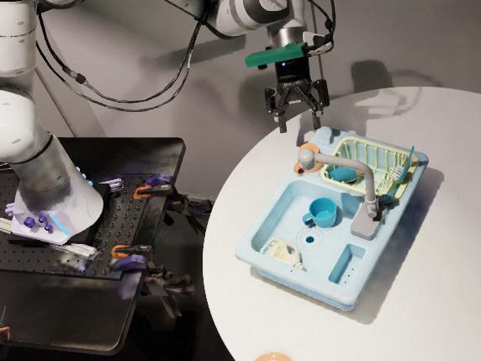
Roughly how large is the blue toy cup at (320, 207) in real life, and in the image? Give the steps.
Physical size ≈ 6.4 cm
Edges: (317, 226), (322, 196)
Size in pixels = √((322 − 317)² + (226 − 196)²) = 30 px
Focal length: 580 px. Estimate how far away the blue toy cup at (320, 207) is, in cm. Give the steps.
Distance = focal length × physical size / size in pixels = 580 × 6.4 / 30 = 123.7 cm
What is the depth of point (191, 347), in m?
2.33
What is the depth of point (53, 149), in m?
1.22
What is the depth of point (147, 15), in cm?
205.2
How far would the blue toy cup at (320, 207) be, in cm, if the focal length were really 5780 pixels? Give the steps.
Distance = focal length × physical size / size in pixels = 5780 × 6.4 / 30 = 1233.1 cm
